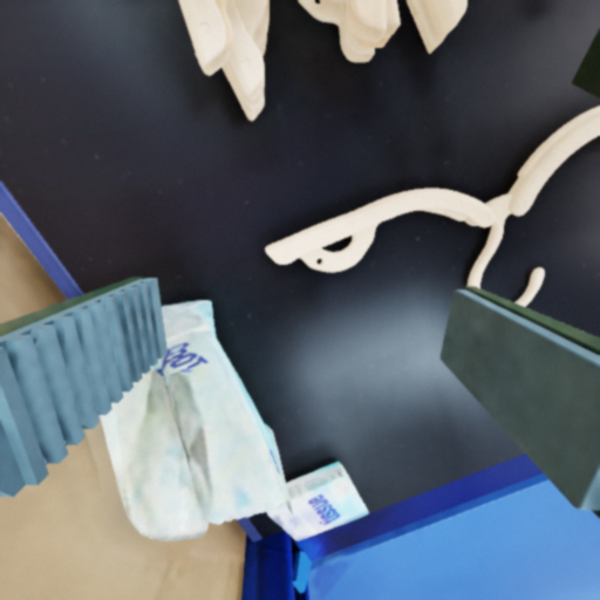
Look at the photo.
### what is distance of the small tissue packet at pixel [335, 506] to the camera
The small tissue packet at pixel [335, 506] sits about 201 mm away.

### From this vantage point, how far off is the light blue tissue pack at pixel [213, 429]?
136 mm, roughly.

### Find the distance between pixel [239, 427] and the camera.
Approximately 138 mm.

### Which is the closer of the two, pixel [124, 536] or pixel [543, 340]?
Pixel [543, 340] is nearer.

### Tell me the distance from the viewpoint to pixel [336, 523].
About 208 mm.

### I'm wondering how far the small tissue packet at pixel [335, 506] is from the light blue tissue pack at pixel [213, 429].
~130 mm

### From the camera's viewpoint, is pixel [410, 217] closer in than pixel [314, 32]?
no

### How far away from the viewer does pixel [510, 99] sit?
144 mm, roughly.

